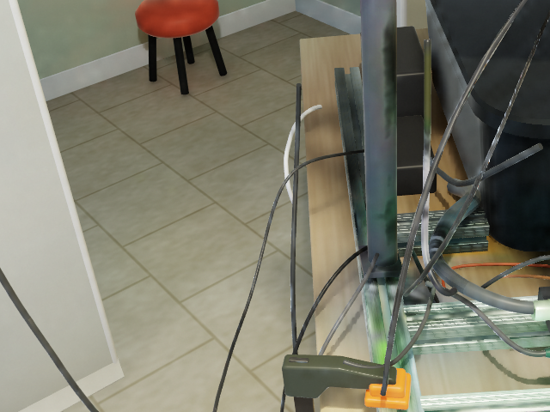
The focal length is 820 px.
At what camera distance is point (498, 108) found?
0.831 metres

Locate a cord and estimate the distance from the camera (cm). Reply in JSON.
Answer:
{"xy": [494, 298], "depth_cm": 74.3}

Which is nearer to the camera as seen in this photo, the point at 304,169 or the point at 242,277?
the point at 242,277

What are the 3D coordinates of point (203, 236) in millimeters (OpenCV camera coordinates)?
(-197, 84, 2242)

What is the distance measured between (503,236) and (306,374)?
0.328 metres

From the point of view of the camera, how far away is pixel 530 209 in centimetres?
88.6

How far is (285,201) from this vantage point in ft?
7.696

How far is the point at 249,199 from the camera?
2370 mm

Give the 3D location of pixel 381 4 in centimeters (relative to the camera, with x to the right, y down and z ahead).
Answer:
(9.1, -17.1, 69.4)

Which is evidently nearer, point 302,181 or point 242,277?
point 242,277

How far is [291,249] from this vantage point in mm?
1048

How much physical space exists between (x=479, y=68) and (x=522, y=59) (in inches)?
10.56

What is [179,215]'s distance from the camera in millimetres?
2334

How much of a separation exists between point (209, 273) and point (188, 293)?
0.293 feet

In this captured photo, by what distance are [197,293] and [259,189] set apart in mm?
474

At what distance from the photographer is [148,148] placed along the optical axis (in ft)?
8.757

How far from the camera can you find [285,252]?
215.0cm

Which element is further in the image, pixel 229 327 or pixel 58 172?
pixel 229 327
